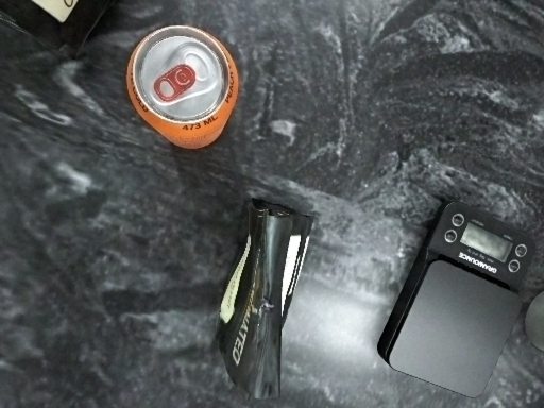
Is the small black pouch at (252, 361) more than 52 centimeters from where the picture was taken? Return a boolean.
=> false
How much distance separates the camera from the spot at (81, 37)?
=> about 32 centimeters
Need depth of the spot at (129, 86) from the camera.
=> about 22 centimeters
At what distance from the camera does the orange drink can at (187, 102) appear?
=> about 22 centimeters
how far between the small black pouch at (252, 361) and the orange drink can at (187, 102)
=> about 17 centimeters
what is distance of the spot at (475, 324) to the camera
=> about 41 centimeters
